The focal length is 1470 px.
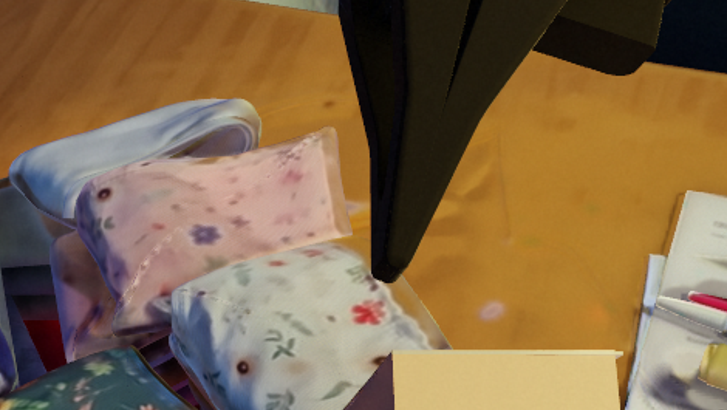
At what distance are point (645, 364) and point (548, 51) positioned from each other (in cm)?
32.3

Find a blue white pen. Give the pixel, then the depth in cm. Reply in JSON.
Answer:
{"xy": [716, 317], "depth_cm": 64.8}

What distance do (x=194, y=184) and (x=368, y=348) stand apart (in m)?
0.105

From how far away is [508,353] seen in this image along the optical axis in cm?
21.4

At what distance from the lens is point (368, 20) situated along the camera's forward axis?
12.70 inches

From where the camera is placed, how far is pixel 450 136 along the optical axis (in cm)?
28.1

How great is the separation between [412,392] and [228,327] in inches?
13.19

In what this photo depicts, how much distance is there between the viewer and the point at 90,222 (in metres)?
0.575

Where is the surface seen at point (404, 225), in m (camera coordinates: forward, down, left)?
(0.281, 0.004, -0.008)

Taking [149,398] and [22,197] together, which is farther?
[22,197]

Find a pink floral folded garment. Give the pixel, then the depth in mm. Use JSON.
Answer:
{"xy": [285, 197], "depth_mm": 610}

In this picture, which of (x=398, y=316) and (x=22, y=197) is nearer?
(x=398, y=316)

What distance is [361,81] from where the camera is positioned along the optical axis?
1.044 feet

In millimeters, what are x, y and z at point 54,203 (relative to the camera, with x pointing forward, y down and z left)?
(621, -1, 129)

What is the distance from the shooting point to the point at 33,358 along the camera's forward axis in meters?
0.629

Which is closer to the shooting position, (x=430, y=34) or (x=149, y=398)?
(x=430, y=34)

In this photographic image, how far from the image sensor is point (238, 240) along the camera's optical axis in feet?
1.911

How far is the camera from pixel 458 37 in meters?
0.280

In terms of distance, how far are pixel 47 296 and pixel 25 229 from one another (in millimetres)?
38
